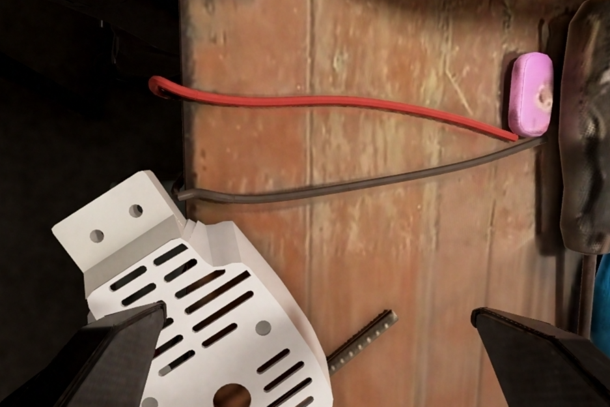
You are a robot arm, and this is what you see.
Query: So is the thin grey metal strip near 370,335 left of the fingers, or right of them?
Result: Easy: right.
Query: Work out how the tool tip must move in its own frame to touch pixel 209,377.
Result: Move 1.5 inches left, 1.8 inches down and 1.0 inches forward.
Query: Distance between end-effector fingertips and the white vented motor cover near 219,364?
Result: Distance is 2.4 inches.
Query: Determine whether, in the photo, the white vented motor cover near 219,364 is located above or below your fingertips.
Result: The white vented motor cover near 219,364 appears below the fingertips in the photo.
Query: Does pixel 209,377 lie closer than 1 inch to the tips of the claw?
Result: nope
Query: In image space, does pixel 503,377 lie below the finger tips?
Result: Yep.
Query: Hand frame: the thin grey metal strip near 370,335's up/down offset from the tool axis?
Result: 2.1 inches down in the wrist view.
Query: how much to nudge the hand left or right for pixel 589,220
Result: Looks like 5.0 inches right.
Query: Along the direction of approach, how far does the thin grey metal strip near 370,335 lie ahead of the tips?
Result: That'd be 2.4 inches.
